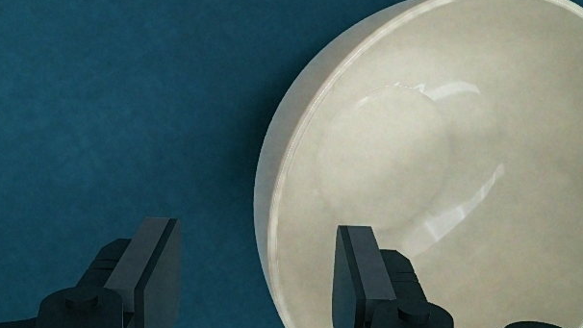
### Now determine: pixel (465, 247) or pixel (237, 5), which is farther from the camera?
pixel (465, 247)

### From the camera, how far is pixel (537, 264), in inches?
around 9.4 in

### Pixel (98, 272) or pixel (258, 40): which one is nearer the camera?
pixel (98, 272)

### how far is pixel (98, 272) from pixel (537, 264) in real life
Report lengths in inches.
around 6.1 in

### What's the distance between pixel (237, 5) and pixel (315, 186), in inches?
around 2.4 in

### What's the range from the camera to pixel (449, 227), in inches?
around 9.9 in

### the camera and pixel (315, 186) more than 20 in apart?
no

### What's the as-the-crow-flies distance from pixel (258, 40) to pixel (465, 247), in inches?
around 3.9 in

